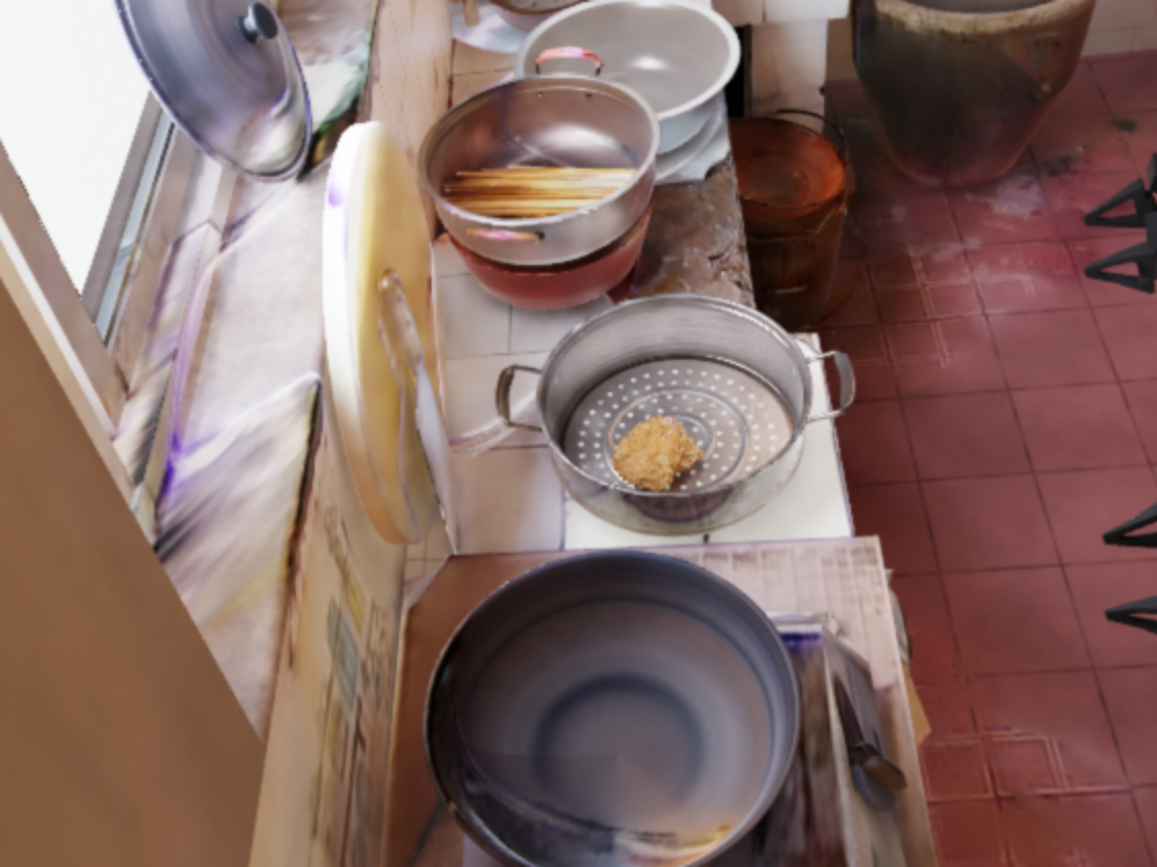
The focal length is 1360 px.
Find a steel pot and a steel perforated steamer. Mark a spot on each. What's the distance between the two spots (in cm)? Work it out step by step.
Steel pot: at (553, 107), depth ≈ 176.0 cm
Steel perforated steamer: at (738, 346), depth ≈ 159.6 cm
Difference across the image ≈ 38.4 cm
Depth difference = 176.0 - 159.6 = 16.4 cm
Distance = √(difference across the image² + depth difference²) = √(38.4² + 16.4²) = 41.8 cm
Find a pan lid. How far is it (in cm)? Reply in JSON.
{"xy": [169, 17], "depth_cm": 120.3}
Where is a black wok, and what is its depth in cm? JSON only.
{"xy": [681, 736], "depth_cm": 113.9}
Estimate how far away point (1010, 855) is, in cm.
196.6
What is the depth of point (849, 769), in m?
1.15
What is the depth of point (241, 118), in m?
1.25
